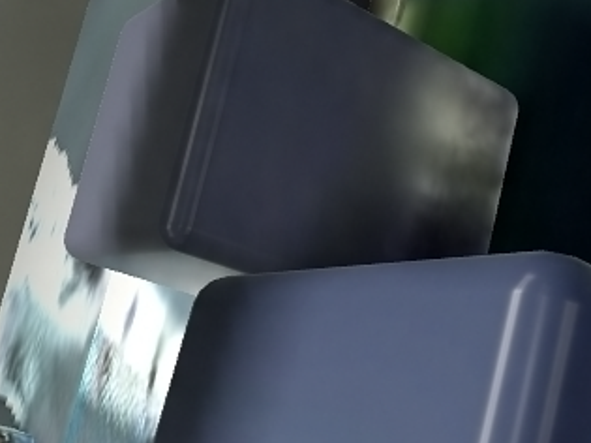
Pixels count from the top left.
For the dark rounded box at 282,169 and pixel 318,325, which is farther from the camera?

dark rounded box at 282,169

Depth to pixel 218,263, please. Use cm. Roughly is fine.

45

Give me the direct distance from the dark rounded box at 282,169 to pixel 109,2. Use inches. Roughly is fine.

47

